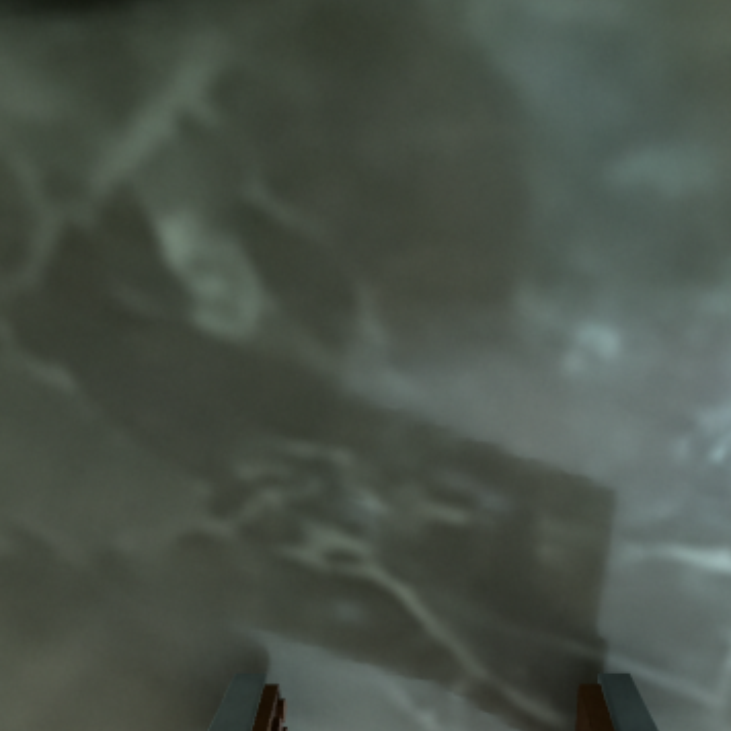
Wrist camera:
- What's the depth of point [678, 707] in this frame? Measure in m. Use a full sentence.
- The camera sees point [678, 707] at a depth of 0.131 metres.
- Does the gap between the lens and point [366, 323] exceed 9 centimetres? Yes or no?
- Yes.
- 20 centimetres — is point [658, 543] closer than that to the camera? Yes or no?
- Yes.
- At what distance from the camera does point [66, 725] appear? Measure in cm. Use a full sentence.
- Measured from the camera, point [66, 725] is 13.7 centimetres away.
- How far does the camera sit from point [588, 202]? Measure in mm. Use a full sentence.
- Point [588, 202] appears at a camera distance of 104 millimetres.
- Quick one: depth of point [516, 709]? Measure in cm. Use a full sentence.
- The distance between the lens and point [516, 709] is 13.2 centimetres.
